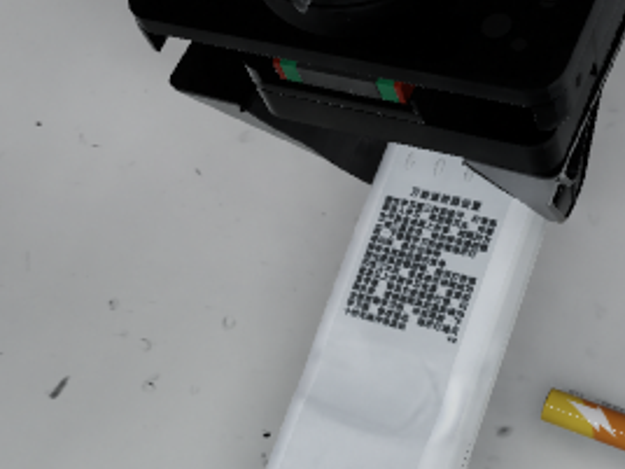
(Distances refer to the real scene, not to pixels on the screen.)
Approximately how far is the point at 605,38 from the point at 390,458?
0.392ft

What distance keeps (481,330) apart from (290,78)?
89mm

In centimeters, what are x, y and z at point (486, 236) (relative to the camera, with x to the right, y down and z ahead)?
(4.4, 0.1, 36.4)

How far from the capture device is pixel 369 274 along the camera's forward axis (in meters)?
0.372

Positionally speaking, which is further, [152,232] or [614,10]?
[152,232]

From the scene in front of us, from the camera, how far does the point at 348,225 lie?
46.5 cm

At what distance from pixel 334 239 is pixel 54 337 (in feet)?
0.312

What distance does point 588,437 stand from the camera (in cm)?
41.8

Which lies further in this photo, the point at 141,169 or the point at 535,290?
the point at 141,169

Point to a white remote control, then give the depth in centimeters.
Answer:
(383, 402), 36.1 centimeters

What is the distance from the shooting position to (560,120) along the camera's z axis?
0.920 ft

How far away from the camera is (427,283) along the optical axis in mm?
365

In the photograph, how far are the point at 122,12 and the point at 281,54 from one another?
23.0cm

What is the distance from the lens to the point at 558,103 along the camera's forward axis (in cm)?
27.6

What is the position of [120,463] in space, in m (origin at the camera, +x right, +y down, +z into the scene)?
(-0.058, 0.069, 0.430)

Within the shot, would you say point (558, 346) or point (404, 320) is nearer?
point (404, 320)

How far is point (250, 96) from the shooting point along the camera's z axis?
33.0 centimetres

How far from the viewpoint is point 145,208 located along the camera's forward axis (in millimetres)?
474
